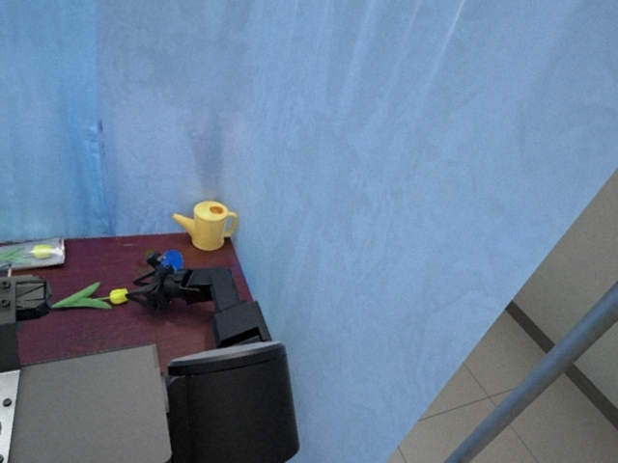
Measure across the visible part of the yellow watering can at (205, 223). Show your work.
True size ≈ 13.7 cm
Opposite edges: (190, 236), (225, 207)
Apparent size = √((225 - 190)² + (236 - 207)²) = 45 px
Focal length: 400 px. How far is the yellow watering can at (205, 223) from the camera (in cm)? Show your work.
Distance from the camera = focal length × true size / apparent size = 400 × 13.7 / 45 = 121.8 cm
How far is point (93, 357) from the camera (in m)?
0.351
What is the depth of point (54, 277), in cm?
101.8
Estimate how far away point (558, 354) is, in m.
0.438
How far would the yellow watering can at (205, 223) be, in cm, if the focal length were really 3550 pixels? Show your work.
Distance from the camera = focal length × true size / apparent size = 3550 × 13.7 / 45 = 1080.8 cm
